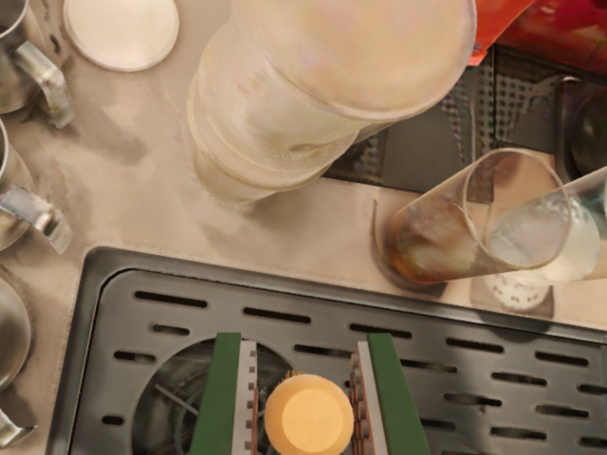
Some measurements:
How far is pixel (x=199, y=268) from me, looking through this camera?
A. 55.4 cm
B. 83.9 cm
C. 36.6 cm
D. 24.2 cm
C
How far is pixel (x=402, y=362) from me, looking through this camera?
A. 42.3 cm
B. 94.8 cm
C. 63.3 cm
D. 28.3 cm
A
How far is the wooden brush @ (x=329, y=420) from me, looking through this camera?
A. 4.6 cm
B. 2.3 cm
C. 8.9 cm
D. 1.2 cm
C
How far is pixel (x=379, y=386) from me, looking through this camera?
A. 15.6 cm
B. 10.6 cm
B
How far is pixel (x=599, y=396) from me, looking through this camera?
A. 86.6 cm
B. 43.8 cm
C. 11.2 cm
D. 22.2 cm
B
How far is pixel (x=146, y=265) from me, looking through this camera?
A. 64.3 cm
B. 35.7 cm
B
